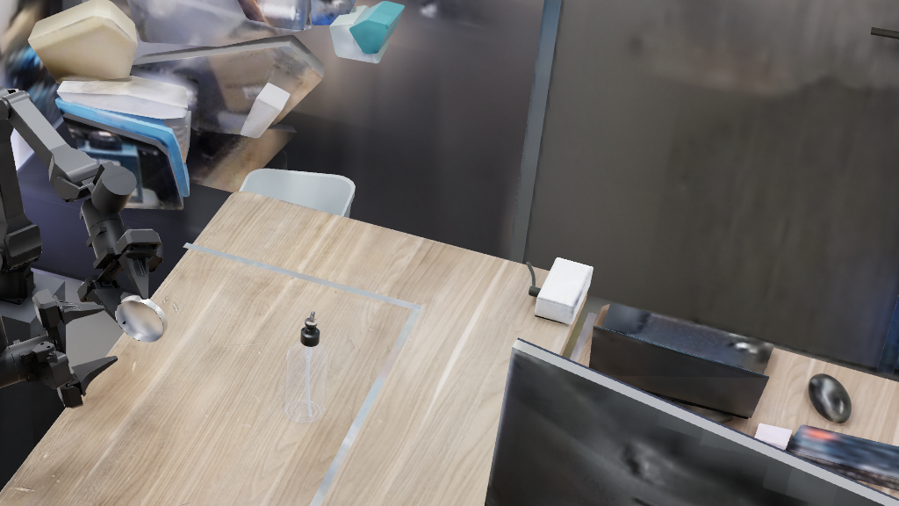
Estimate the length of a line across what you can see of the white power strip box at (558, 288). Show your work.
Physical span ≈ 8.1 cm
Edge pixels: (544, 282), (582, 300)
Span in the image = √((582 - 544)² + (300 - 282)²) = 42 px
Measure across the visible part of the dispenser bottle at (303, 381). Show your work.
Physical span ≈ 7.1 cm
Edge pixels: (284, 380), (327, 384)
Span in the image = √((327 - 284)² + (384 - 380)²) = 43 px
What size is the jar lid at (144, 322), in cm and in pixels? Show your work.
Physical span ≈ 8.7 cm
Edge pixels: (122, 300), (160, 338)
Span in the image = √((160 - 122)² + (338 - 300)²) = 54 px
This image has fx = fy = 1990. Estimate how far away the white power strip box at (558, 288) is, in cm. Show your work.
Distance from the camera = focal length × physical span / span in the image = 1990 × 8.1 / 42 = 383.8 cm
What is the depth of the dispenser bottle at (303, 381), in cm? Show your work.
Distance from the camera = focal length × physical span / span in the image = 1990 × 7.1 / 43 = 328.6 cm
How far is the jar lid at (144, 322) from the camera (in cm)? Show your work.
Distance from the camera = focal length × physical span / span in the image = 1990 × 8.7 / 54 = 320.6 cm
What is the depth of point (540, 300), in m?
3.606
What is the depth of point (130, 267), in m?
3.117
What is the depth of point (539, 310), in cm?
361.8
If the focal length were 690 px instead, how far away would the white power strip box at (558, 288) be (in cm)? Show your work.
Distance from the camera = focal length × physical span / span in the image = 690 × 8.1 / 42 = 133.1 cm
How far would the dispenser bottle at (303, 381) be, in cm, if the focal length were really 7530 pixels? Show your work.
Distance from the camera = focal length × physical span / span in the image = 7530 × 7.1 / 43 = 1243.3 cm
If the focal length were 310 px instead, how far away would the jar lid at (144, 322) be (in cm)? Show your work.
Distance from the camera = focal length × physical span / span in the image = 310 × 8.7 / 54 = 49.9 cm
